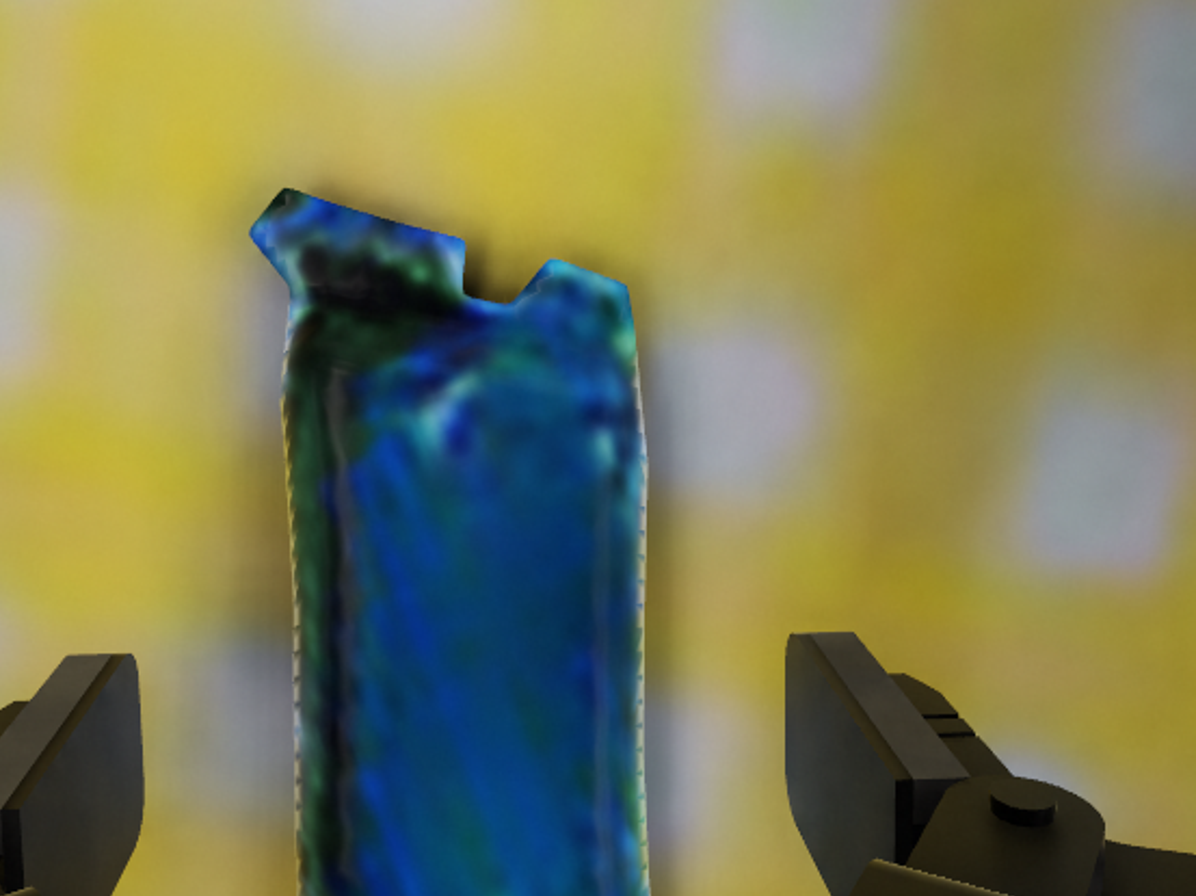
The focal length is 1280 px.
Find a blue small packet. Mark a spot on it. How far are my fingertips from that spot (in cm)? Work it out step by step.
Where the fingertips would meet: at (464, 716), depth ≈ 14.8 cm
Blue small packet: at (440, 503), depth ≈ 15.3 cm
Ahead = object depth - fingertip depth = 15.3 - 14.8 = 0.5 cm
Right of the fingertips ≈ -0.3 cm
Down from the fingertips ≈ -2.4 cm
Distance = √(ahead² + right² + down²) = √(0.5² + (-0.3)² + (-2.4)²) = 2.5 cm
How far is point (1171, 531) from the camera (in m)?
0.177
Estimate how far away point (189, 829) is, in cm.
17.7
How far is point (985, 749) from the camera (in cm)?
12.3
